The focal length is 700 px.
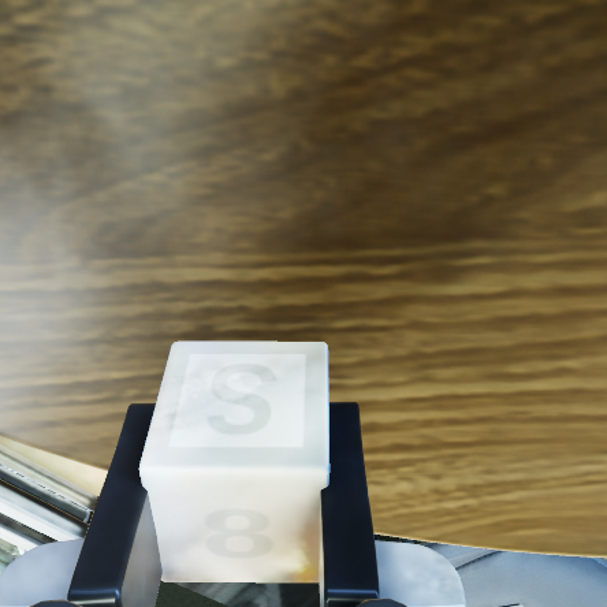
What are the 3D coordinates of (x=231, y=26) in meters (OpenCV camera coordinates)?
(-0.012, -0.047, 0.116)

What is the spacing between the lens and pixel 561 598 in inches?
48.09

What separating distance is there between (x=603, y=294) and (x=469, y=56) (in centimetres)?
6.1

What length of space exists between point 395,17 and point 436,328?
2.65 inches

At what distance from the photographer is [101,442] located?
0.175m

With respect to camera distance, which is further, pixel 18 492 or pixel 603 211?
pixel 18 492

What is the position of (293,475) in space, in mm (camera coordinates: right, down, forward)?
(-1, 25, 107)

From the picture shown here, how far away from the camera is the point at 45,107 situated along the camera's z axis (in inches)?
4.91

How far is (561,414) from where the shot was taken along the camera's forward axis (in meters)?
0.168

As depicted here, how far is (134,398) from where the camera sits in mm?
166

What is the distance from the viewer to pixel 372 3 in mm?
114

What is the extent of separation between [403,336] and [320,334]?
1.8 cm

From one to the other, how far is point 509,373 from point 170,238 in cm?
8.1

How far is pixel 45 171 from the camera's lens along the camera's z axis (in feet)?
0.434

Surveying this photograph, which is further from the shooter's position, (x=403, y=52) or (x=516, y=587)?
(x=516, y=587)

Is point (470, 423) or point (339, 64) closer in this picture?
point (339, 64)

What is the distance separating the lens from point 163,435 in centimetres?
11.2
